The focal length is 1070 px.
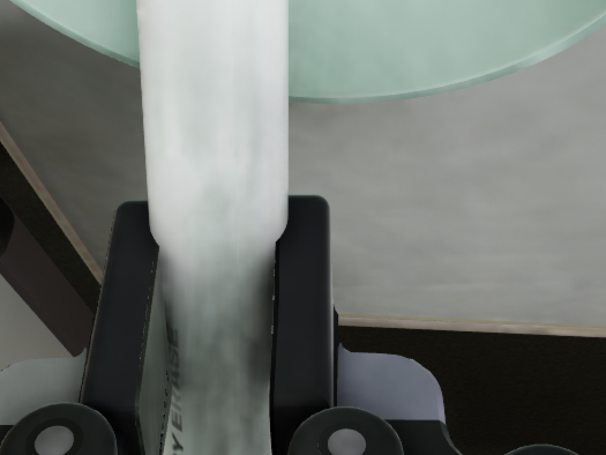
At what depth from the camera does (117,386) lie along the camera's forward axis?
0.396ft

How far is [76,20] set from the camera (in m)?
0.23

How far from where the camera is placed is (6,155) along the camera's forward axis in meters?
1.90

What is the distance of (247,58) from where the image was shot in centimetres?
12.1

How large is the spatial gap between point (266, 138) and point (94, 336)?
1.22 inches

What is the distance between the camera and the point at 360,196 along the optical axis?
16.30 inches

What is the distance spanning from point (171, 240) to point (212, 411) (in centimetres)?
2.7

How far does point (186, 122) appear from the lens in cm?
12.5

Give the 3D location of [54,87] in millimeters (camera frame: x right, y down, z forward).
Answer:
(-88, -50, 376)

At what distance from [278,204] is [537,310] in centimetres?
36.0

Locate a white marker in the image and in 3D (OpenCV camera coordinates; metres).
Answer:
[200, 54], at (-0.012, -0.020, 0.120)

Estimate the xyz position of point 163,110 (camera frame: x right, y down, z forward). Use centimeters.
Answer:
(-1.7, -1.4, 12.6)

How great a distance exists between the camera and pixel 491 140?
0.37 metres

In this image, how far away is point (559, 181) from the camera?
0.39m

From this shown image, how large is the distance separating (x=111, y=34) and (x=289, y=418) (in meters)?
0.13
